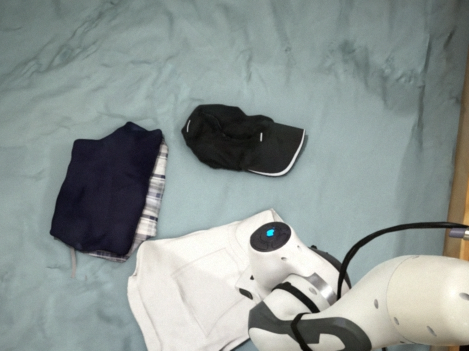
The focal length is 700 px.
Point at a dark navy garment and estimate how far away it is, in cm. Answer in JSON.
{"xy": [111, 172], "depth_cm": 149.8}
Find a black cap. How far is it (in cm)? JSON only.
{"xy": [275, 144], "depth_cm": 153.3}
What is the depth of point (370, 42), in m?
1.663
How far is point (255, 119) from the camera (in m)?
1.552
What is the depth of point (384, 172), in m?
1.540
